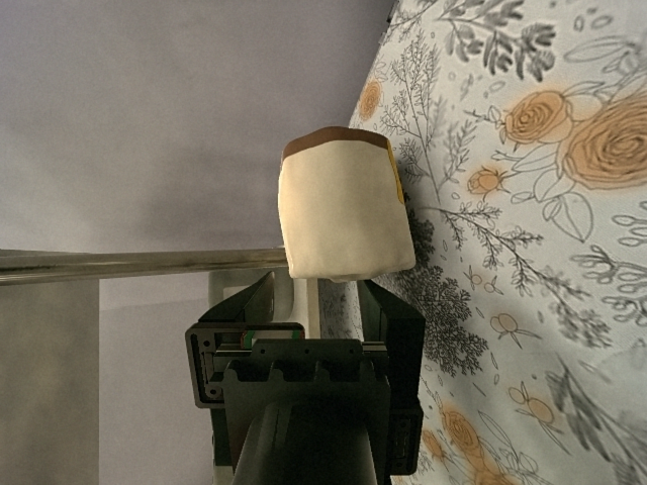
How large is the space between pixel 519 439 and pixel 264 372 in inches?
6.43

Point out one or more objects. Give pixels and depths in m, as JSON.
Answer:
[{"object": "beige paper towel roll", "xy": [348, 172], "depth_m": 0.154}]

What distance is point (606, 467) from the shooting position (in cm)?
10.3

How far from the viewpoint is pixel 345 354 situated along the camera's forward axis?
0.099 m

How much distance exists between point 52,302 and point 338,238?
0.337m

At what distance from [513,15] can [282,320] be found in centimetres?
36.9

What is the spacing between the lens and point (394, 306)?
12.7cm

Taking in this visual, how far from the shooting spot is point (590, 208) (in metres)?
0.105

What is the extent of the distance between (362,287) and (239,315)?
92mm

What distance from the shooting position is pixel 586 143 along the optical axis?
0.347 ft

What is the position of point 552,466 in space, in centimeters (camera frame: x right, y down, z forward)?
(12.7, 12.4, 12.0)

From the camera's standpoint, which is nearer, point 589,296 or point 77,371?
point 589,296

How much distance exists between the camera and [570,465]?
113 millimetres

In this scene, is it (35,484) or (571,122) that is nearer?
(571,122)

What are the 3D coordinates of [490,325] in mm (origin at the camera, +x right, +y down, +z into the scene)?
(113, 56, 145)

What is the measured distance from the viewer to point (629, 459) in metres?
0.097

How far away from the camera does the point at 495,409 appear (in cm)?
14.4

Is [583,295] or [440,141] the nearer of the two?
[583,295]
